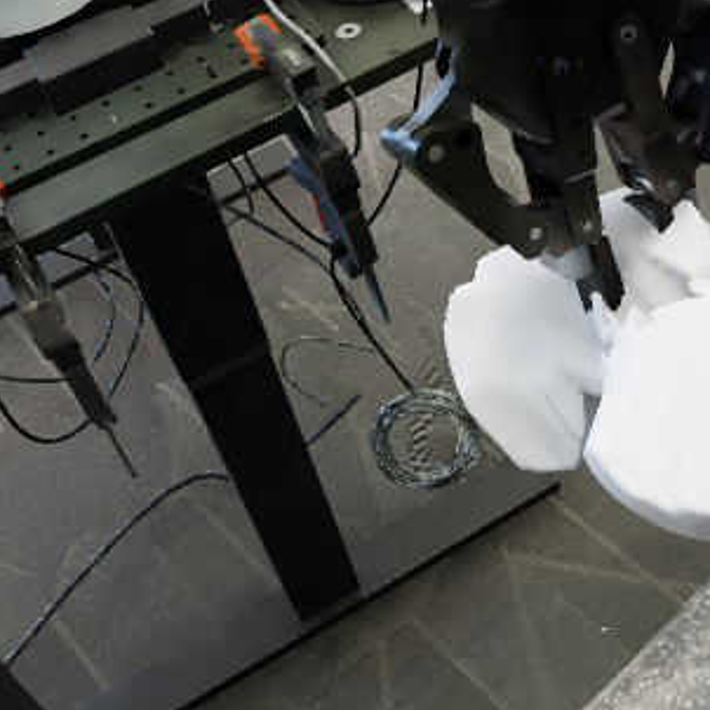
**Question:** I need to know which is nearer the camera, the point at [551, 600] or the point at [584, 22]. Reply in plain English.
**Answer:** The point at [584, 22] sits closer.

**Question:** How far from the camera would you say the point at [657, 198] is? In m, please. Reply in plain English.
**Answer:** Close to 0.40 m.

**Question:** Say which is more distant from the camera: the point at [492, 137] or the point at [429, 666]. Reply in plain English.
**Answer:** Probably the point at [492, 137].

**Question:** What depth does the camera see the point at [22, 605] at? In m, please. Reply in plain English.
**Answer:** Close to 1.61 m.

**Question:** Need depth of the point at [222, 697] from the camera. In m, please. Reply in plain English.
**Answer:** Close to 1.47 m.

